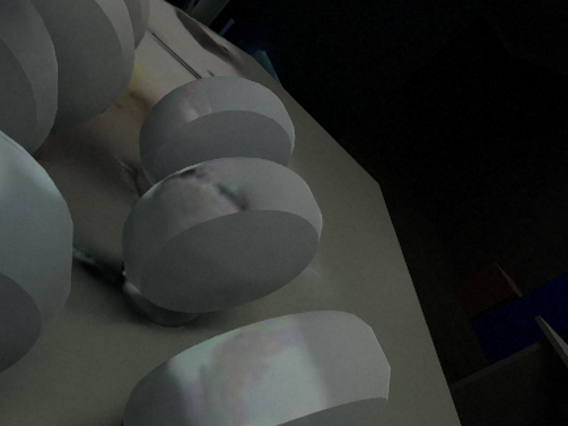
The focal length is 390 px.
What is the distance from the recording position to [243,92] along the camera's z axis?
0.295 metres

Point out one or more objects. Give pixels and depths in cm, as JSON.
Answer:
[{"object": "lamp housing", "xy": [242, 209], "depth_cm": 21.3}]

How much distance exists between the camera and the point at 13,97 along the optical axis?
0.546ft

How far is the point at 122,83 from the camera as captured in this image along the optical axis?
265 millimetres

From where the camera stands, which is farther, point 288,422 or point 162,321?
point 162,321

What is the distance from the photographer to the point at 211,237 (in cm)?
21.6

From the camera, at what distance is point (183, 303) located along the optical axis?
261 mm

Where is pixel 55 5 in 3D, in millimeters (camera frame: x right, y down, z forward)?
(-124, -112, 210)

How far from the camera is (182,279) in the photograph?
23.4cm

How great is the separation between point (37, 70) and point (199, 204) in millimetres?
93

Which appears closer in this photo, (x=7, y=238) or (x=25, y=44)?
(x=7, y=238)

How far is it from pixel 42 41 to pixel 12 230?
0.109 m

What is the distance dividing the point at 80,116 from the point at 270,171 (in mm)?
144

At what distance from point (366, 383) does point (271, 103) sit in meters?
0.218

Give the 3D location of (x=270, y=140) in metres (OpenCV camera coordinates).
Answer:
(-0.012, -0.060, 0.321)

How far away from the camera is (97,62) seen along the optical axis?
0.241 metres

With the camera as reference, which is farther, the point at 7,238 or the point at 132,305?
the point at 132,305

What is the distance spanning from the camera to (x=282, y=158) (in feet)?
1.131
